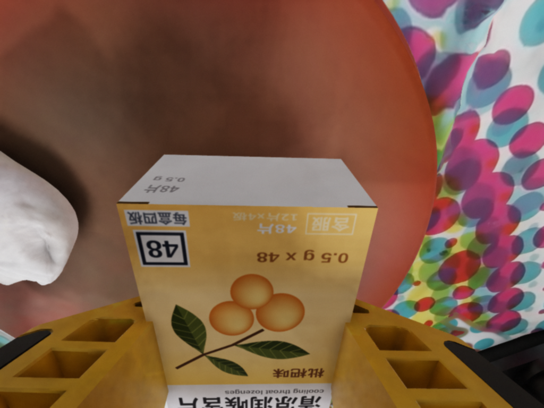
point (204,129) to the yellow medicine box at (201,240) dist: 3.5 inches.
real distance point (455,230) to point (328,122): 5.8 inches.
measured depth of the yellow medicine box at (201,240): 2.3 inches.
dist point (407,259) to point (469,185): 2.8 inches.
